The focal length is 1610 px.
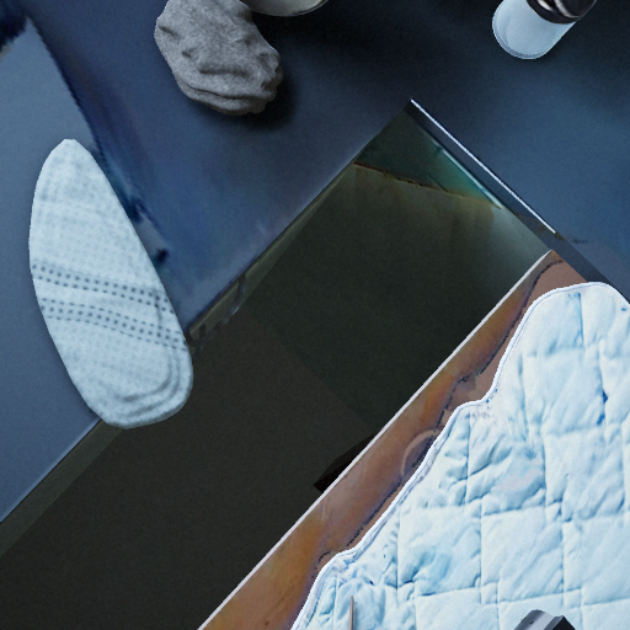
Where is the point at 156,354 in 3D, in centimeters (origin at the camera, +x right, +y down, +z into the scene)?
(-13.8, 3.5, 141.0)

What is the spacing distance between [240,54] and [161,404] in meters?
0.33

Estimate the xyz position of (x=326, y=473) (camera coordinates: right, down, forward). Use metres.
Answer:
(0.016, 0.216, 2.208)

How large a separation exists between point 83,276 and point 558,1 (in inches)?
19.99

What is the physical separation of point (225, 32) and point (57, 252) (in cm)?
25.8

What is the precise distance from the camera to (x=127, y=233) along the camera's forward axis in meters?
1.44

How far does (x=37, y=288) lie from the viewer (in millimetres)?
1407

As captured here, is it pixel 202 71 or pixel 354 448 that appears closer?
pixel 202 71

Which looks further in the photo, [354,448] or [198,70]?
[354,448]

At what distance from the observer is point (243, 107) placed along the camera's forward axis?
58.06 inches

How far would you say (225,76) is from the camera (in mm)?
1471

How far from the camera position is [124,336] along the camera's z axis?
1.41m

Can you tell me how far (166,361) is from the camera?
4.628ft

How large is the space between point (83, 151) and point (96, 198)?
0.151 ft

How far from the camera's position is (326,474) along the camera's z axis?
2193 millimetres

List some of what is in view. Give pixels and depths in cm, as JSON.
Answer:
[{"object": "striped cloth", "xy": [103, 272], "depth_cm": 141.9}, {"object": "crumpled rag", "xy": [223, 79], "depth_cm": 146.9}]

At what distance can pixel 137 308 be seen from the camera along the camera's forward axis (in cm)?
141.9
